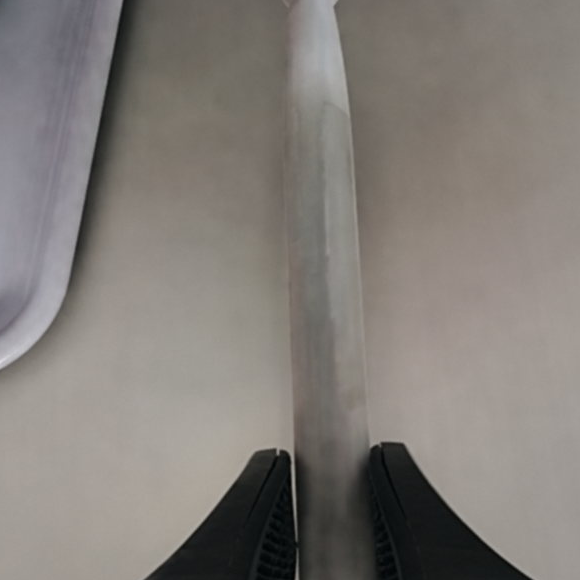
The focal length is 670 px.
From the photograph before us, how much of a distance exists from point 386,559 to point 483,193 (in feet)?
0.449

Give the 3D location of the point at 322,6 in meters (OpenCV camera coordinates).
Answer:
(0.007, -0.058, 0.140)

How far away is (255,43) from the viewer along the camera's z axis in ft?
0.717

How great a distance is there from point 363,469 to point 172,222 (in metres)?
0.112

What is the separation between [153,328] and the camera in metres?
0.196

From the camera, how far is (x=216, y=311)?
0.646ft

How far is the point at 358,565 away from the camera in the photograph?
0.112m

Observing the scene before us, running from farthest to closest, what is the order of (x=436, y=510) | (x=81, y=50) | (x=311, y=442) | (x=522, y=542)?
(x=81, y=50), (x=522, y=542), (x=311, y=442), (x=436, y=510)

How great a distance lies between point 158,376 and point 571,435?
12.0cm

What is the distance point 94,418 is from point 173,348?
29 millimetres

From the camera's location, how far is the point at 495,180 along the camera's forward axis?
0.207 meters

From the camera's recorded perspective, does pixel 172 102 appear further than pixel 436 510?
Yes

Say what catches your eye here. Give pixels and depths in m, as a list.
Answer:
- drumstick [320, 375]: 0.119 m

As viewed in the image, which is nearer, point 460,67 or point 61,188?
point 61,188

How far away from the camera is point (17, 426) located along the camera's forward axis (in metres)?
0.189

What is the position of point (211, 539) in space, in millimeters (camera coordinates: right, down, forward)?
(-11, 34, 92)

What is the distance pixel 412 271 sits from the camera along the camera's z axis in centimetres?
20.0

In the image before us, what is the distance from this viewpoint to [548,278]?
7.85 inches
